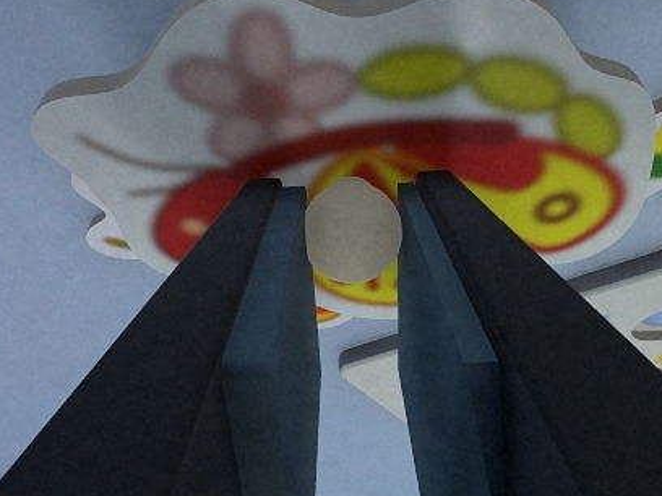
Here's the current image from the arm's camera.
closest to cam between pixel (494, 404) and pixel (640, 135)?
pixel (494, 404)

From the camera's point of view, which is nearer: pixel (341, 7) or pixel (167, 222)?
pixel (341, 7)

How far is pixel (609, 177) from me, looking through this camera, in centimeters? No need to be exact. Leave out the unit.
7

